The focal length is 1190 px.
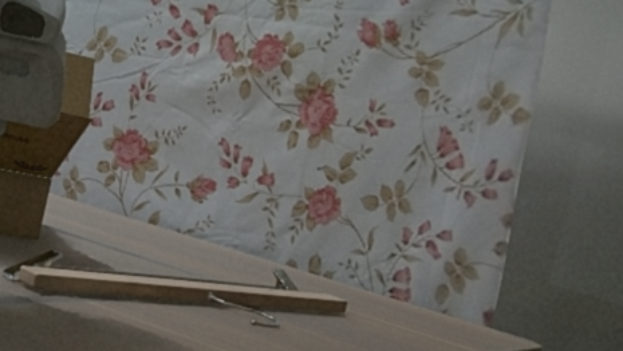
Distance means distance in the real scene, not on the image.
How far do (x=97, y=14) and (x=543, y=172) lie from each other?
834mm

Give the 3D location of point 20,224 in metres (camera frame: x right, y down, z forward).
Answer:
(-0.295, 0.050, 1.228)

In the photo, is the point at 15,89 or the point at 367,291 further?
the point at 367,291

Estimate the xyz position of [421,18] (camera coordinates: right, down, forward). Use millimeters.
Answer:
(136, -195, 1474)

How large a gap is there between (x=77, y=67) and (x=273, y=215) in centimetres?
47.5

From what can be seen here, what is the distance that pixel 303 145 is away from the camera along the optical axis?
1.533 meters

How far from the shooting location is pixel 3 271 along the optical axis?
3.260ft

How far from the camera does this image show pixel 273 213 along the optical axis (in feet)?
5.064

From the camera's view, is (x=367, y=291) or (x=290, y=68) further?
(x=290, y=68)

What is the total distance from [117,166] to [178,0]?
0.802 feet

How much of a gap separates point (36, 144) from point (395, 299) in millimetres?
476

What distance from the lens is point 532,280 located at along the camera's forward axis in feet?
6.810

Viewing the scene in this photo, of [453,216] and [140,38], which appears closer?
[453,216]

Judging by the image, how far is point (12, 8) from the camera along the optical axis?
2.814ft

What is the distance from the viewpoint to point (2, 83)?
0.901 metres

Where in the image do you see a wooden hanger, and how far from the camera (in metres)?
[34, 269], 0.977 metres

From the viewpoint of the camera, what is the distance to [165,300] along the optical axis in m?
1.060

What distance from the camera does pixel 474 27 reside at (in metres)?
1.439
